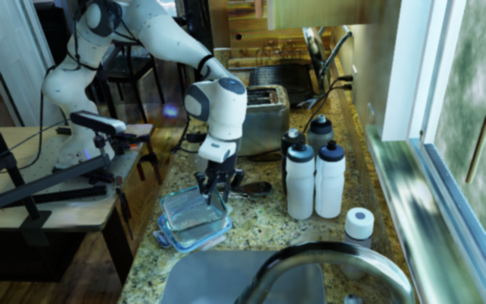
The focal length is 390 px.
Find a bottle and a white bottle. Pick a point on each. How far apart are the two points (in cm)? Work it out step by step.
Bottle: at (330, 156), depth ≈ 98.1 cm
White bottle: at (301, 188), depth ≈ 102.9 cm
Difference in the image plane ≈ 10.7 cm
Depth difference = 102.9 - 98.1 = 4.8 cm
Straight-line distance = √(difference in the image plane² + depth difference²) = √(10.7² + 4.8²) = 11.7 cm
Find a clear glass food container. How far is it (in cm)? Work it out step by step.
Position in the image: (178, 206)
Edge pixels: (165, 222), (224, 202)
Apparent span = √((224 - 165)² + (222 - 202)²) = 62 px
True span ≈ 16.4 cm
Depth = focal length × true span / apparent span = 390 × 16.4 / 62 = 103.2 cm
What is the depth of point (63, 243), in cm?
176.4
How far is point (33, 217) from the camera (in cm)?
130.5
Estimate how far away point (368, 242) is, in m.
0.86
